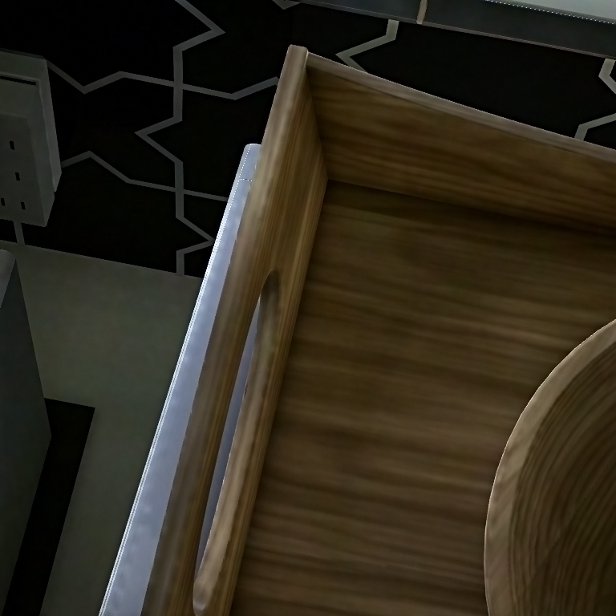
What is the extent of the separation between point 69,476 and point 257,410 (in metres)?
0.355

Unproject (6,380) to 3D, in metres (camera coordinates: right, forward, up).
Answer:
(-0.152, 0.792, -0.036)

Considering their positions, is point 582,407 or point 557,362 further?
point 557,362

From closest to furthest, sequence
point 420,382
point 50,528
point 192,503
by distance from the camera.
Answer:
point 192,503 → point 420,382 → point 50,528

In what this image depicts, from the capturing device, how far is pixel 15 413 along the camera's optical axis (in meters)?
0.833

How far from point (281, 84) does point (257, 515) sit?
181 mm

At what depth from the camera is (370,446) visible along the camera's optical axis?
65.9 centimetres

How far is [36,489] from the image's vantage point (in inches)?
37.03

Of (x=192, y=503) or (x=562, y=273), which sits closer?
(x=192, y=503)

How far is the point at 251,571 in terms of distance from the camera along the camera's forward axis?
2.070 feet

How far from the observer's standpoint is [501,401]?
0.672m

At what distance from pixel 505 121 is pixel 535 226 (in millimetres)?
55

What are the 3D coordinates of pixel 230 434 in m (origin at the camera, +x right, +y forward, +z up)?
(-0.033, 0.666, -0.053)

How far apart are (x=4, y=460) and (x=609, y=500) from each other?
34.2cm

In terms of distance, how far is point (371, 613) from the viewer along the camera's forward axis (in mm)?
626

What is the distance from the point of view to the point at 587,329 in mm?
691

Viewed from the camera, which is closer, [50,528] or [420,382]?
[420,382]

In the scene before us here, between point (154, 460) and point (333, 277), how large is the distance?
0.114 meters

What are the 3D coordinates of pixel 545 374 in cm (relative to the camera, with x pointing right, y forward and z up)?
(10.3, 67.9, -2.9)

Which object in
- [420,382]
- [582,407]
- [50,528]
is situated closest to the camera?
[582,407]

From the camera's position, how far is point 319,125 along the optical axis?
2.287 feet

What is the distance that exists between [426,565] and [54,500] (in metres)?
0.385

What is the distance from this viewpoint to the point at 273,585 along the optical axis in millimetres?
629
